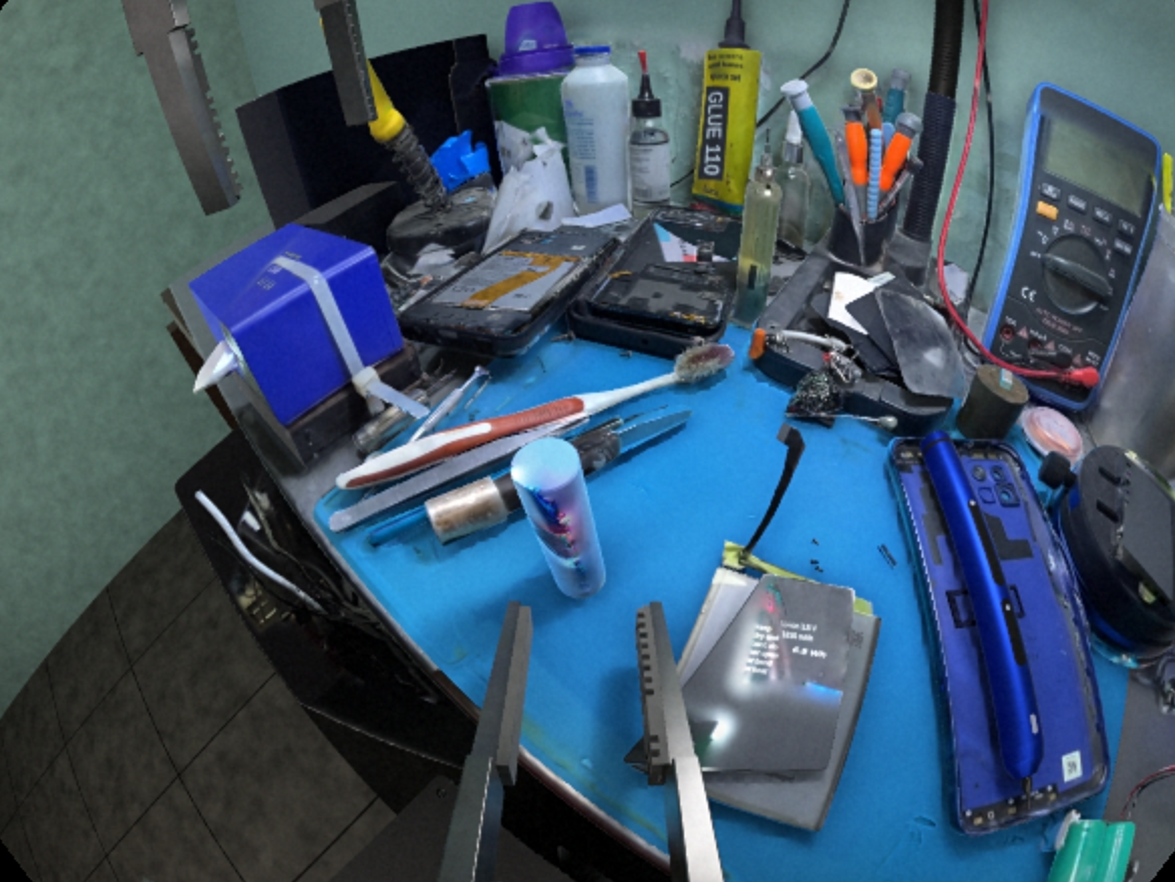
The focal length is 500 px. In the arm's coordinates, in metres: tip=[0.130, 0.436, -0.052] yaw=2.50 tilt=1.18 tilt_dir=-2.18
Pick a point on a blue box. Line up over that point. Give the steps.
Blue box: pixel (266, 321)
Going straight down, the gripper lands at: (591, 645)
Error right in the image ≈ -0.137 m
Error up in the image ≈ 0.101 m
Image right, in the arm's axes = (cos(yaw), sin(yaw)) = (cos(2.50), sin(2.50)) = (-0.801, 0.598)
Image up, in the arm's axes = (-sin(yaw), cos(yaw)) = (-0.598, -0.801)
Move = error right × image right + error up × image up = -0.137 × (-0.801, 0.598) + 0.101 × (-0.598, -0.801) = (0.049, -0.163) m
New position = tip + move = (0.130, 0.436) + (0.049, -0.163) = (0.179, 0.273) m
Distance to move = √(0.049² + (-0.163)²) = 0.170 m
Lined up to begin with (within 0.02 m)? 0.170 ≥ 0.02, so no
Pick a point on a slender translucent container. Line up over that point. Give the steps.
Slender translucent container: pixel (757, 284)
Going straight down, the gripper lands at: (591, 645)
Error right in the image ≈ 0.094 m
Error up in the image ≈ 0.177 m
Image right, in the arm's axes = (cos(yaw), sin(yaw)) = (cos(2.50), sin(2.50)) = (-0.801, 0.598)
Image up, in the arm's axes = (-sin(yaw), cos(yaw)) = (-0.598, -0.801)
Move = error right × image right + error up × image up = 0.094 × (-0.801, 0.598) + 0.177 × (-0.598, -0.801) = (-0.181, -0.086) m
New position = tip + move = (0.130, 0.436) + (-0.181, -0.086) = (-0.051, 0.350) m
Distance to move = √((-0.181)² + (-0.086)²) = 0.200 m
Lined up to begin with (within 0.02 m)? 0.200 ≥ 0.02, so no
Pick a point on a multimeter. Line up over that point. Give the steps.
Multimeter: pixel (1085, 204)
Going straight down, the gripper lands at: (591, 645)
Error right in the image ≈ 0.280 m
Error up in the image ≈ 0.139 m
Image right, in the arm's axes = (cos(yaw), sin(yaw)) = (cos(2.50), sin(2.50)) = (-0.801, 0.598)
Image up, in the arm's axes = (-sin(yaw), cos(yaw)) = (-0.598, -0.801)
Move = error right × image right + error up × image up = 0.280 × (-0.801, 0.598) + 0.139 × (-0.598, -0.801) = (-0.307, 0.056) m
New position = tip + move = (0.130, 0.436) + (-0.307, 0.056) = (-0.177, 0.492) m
Distance to move = √((-0.307)² + 0.056²) = 0.312 m
Lined up to begin with (within 0.02 m)? 0.312 ≥ 0.02, so no
